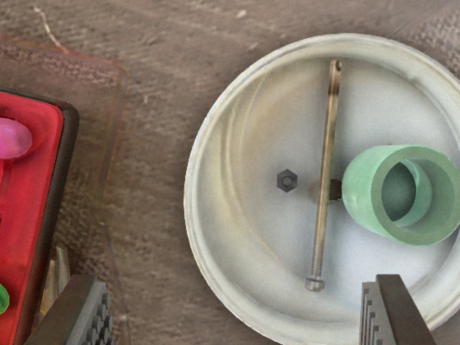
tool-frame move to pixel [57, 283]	left: 0.058 m, down: 0.027 m and forward: 0.062 m
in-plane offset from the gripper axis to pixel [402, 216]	right: 0.050 m and down: 0.014 m
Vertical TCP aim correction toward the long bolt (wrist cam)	up
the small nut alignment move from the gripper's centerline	right: 0.013 m and up: 0.003 m
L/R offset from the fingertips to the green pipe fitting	right: 0.057 m
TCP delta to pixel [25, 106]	left: 0.064 m, up: 0.027 m and forward: 0.069 m
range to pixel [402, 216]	0.222 m
